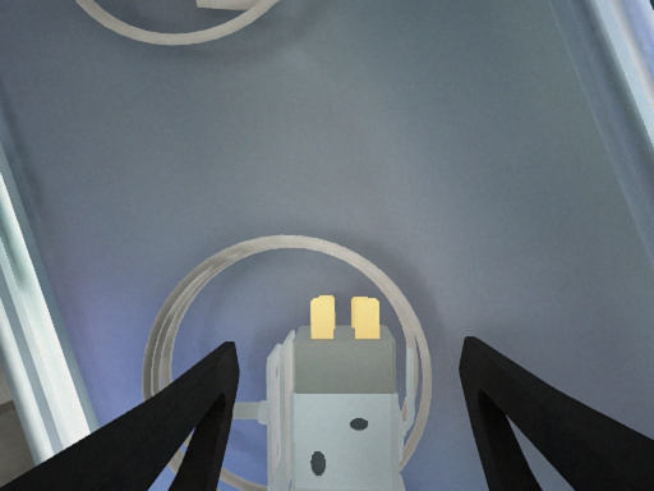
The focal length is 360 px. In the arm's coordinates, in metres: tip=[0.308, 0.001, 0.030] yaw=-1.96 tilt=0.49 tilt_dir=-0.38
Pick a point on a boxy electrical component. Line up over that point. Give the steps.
Boxy electrical component: at (97, 12)
Where the gripper would land: (347, 347)
Error right in the picture ≈ -0.074 m
Error up in the picture ≈ 0.104 m
Picture right, in the arm's axes = (cos(yaw), sin(yaw)) = (cos(-1.96), sin(-1.96)) = (-0.379, -0.925)
Picture up, in the arm's axes = (-sin(yaw), cos(yaw)) = (0.925, -0.379)
Move = error right · picture right + error up · picture up = -0.074 · (-0.379, -0.925) + 0.104 · (0.925, -0.379) = (0.124, 0.029) m
New position = tip + move = (0.308, 0.001) + (0.124, 0.029) = (0.432, 0.030) m
Length of the move = √(0.124² + 0.029²) = 0.127 m
Lined up to begin with (within 0.02 m)? 0.127 ≥ 0.02, so no
